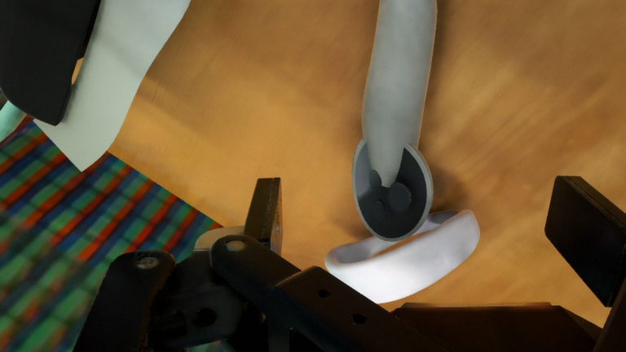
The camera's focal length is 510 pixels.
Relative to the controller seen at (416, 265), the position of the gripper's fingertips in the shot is higher.
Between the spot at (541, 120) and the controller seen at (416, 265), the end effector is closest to the controller seen at (416, 265).
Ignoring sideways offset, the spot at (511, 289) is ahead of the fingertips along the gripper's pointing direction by 14.8 centimetres.
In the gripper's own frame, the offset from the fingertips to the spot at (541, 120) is 10.3 centimetres to the right, 1.8 centimetres down and 13.0 centimetres forward.
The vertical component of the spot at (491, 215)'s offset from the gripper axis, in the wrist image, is 9.0 centimetres down.
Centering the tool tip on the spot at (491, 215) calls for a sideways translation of 8.9 centimetres to the right.
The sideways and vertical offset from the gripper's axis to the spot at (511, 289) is 11.4 centimetres to the right and 15.4 centimetres down.
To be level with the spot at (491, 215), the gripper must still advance 14.5 centimetres.
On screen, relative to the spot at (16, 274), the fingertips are higher.
